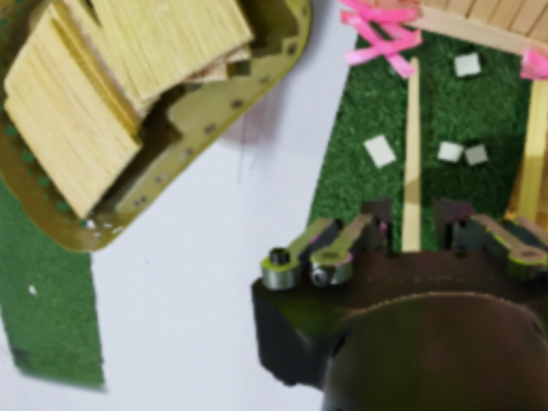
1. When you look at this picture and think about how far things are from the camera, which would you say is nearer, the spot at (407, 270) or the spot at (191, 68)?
The spot at (407, 270) is nearer.
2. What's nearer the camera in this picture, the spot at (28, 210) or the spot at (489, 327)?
The spot at (489, 327) sits closer.
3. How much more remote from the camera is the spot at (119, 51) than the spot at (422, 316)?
0.218 m more distance.
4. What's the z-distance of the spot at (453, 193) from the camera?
It's about 0.233 m away.
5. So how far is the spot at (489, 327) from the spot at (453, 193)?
Estimated: 0.165 m.
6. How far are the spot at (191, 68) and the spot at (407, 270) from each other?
~0.213 m
